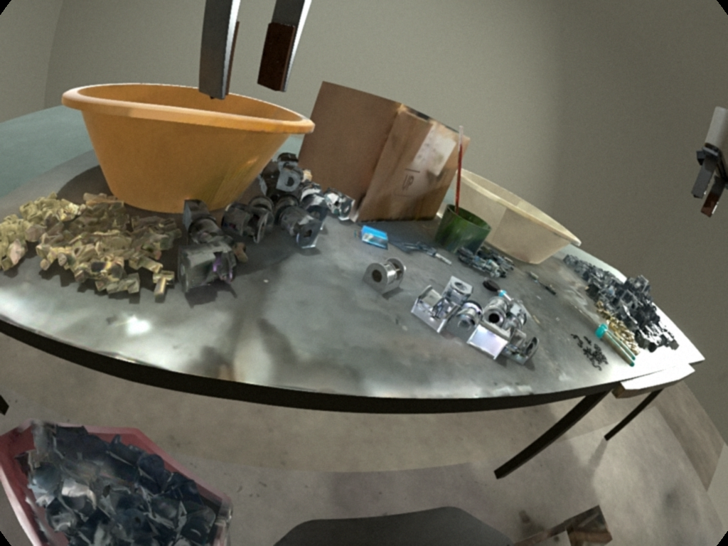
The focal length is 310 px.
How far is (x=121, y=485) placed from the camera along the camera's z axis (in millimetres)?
184

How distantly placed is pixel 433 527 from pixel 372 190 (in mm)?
635

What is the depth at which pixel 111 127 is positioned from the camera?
0.652 feet

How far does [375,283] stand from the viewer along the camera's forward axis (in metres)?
0.32

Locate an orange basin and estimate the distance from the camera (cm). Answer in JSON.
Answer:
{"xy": [214, 148], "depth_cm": 25.9}

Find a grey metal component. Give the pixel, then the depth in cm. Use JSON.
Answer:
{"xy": [341, 203], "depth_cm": 46.3}

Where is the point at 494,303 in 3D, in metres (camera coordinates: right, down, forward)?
(0.156, 0.037, 0.344)

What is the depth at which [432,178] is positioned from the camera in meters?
0.53

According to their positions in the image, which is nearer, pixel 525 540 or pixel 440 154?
pixel 440 154

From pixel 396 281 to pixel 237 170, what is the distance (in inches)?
8.56

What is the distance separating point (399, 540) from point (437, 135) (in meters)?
0.72

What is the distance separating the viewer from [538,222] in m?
0.54

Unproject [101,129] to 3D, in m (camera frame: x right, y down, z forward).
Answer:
(-0.259, -0.142, 0.201)

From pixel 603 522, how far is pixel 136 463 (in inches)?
44.73

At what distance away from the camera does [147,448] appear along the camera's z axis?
256 millimetres

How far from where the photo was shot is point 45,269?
0.511 feet

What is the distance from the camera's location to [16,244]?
14.3 centimetres

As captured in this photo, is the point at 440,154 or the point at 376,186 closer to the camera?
the point at 376,186

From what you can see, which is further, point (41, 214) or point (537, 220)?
point (537, 220)
